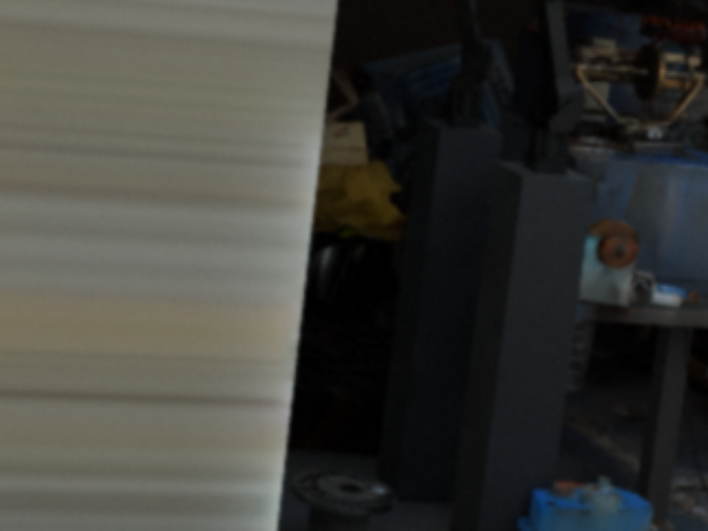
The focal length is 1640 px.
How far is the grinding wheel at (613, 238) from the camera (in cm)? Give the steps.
True size ≈ 9.7 cm
Endpoints: (604, 220), (627, 266)
Apparent size = √((627 − 604)² + (266 − 220)²) = 51 px
Distance from the camera = focal length × true size / apparent size = 1640 × 9.7 / 51 = 311.9 cm
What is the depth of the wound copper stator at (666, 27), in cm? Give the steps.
True size ≈ 12.9 cm
Endpoints: (640, 27), (705, 27)
Apparent size = 705 − 640 = 65 px
Distance from the camera = focal length × true size / apparent size = 1640 × 12.9 / 65 = 325.5 cm
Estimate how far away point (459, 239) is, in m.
3.478
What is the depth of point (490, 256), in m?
3.111
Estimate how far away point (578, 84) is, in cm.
304.1
